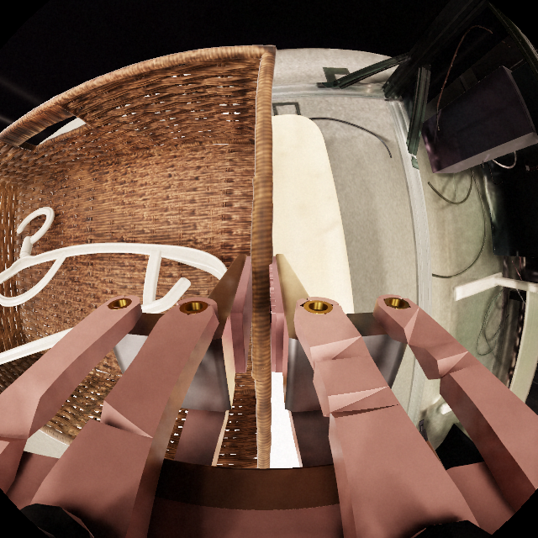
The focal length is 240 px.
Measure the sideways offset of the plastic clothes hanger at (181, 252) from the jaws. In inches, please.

left 2.7 inches

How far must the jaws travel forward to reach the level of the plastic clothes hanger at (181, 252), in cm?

roughly 8.1 centimetres

